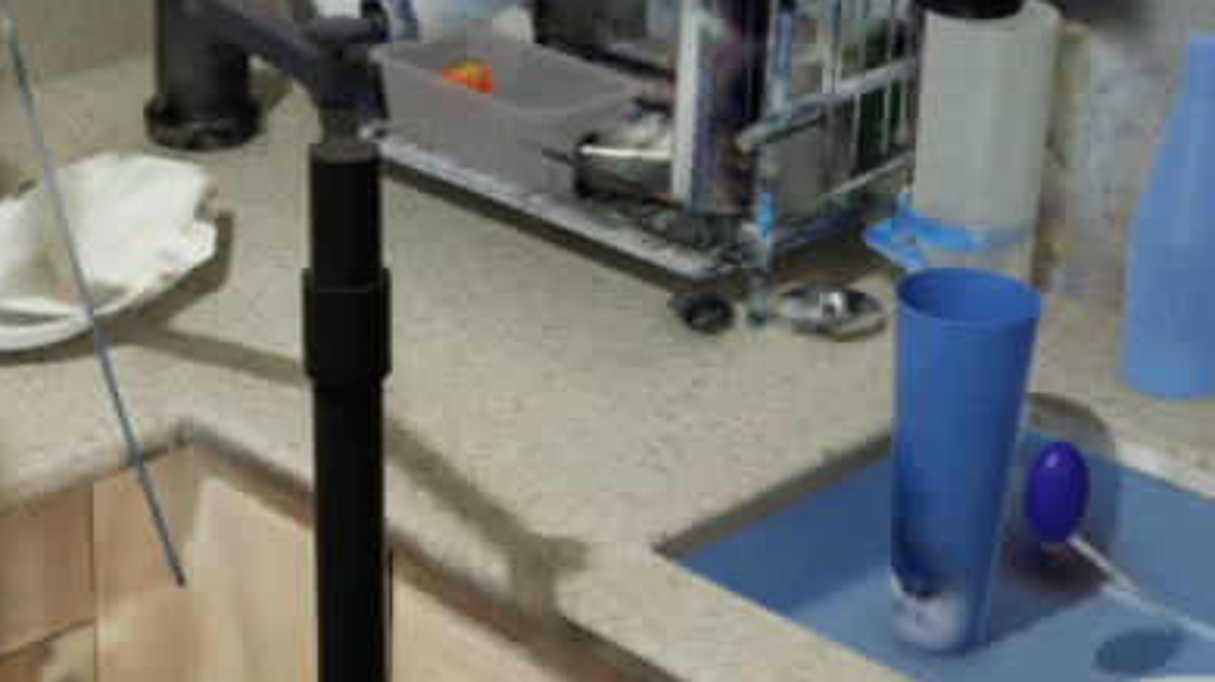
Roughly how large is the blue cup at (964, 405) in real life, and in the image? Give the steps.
Real size ≈ 26.2 cm
Endpoints: (957, 657), (968, 267)
Size in pixels = sqrt((968 - 957)^2 + (657 - 267)^2) = 390 px
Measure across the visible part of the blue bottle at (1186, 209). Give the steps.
Real size ≈ 26.1 cm
Endpoints: (1166, 397), (1207, 31)
Size in pixels = sqrt((1207 - 1166)^2 + (397 - 31)^2) = 368 px
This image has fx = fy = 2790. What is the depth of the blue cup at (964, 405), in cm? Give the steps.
Depth = focal length * real size / size in pixels = 2790 * 26.2 / 390 = 187.4 cm
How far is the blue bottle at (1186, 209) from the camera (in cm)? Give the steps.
Depth = focal length * real size / size in pixels = 2790 * 26.1 / 368 = 197.9 cm
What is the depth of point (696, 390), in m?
1.960
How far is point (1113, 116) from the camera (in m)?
2.036
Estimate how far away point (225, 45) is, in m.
2.372
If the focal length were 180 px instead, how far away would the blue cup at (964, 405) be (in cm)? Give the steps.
Depth = focal length * real size / size in pixels = 180 * 26.2 / 390 = 12.1 cm
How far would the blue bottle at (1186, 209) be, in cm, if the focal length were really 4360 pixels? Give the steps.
Depth = focal length * real size / size in pixels = 4360 * 26.1 / 368 = 309.2 cm
